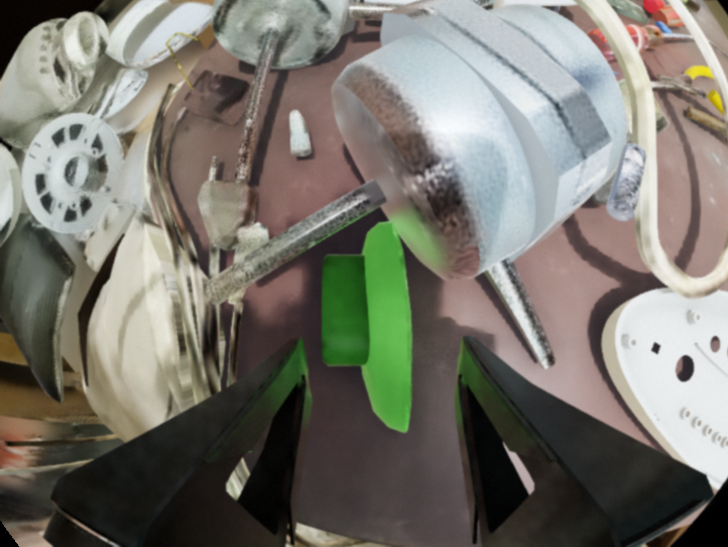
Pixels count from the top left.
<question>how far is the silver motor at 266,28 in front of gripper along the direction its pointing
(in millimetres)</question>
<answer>107 millimetres.</answer>
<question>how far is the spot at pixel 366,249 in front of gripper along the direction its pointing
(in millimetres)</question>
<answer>36 millimetres.</answer>
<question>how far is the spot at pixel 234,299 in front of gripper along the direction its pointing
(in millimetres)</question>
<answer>43 millimetres.</answer>
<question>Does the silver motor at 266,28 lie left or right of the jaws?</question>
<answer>Left.</answer>
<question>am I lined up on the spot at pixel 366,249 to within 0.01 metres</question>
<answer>No.</answer>
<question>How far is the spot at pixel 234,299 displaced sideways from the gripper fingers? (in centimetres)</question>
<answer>6.9 centimetres to the left.</answer>
